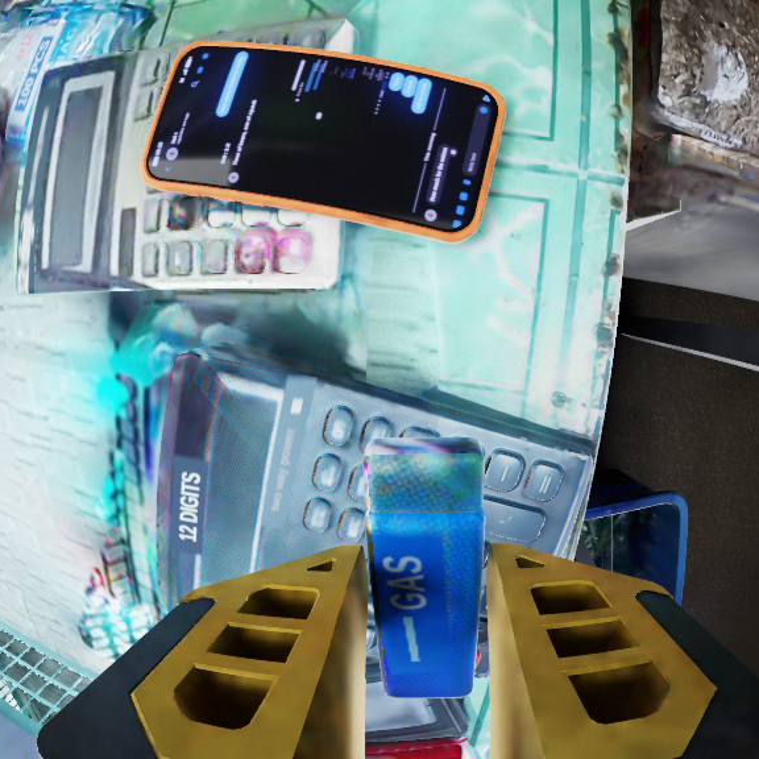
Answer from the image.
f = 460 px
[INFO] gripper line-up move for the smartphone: left 4 cm / up 10 cm
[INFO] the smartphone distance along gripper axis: 14 cm
